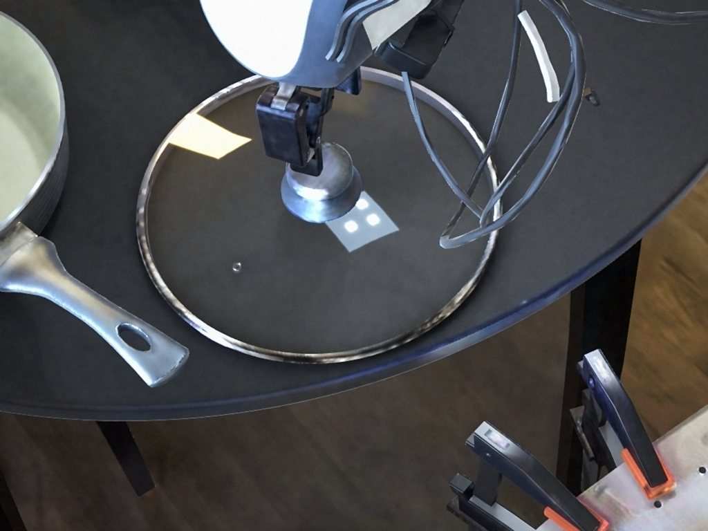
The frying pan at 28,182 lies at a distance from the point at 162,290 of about 15.2 centimetres.
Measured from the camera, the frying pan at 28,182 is 107.5 centimetres away.
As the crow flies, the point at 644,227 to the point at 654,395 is 81.0 centimetres.
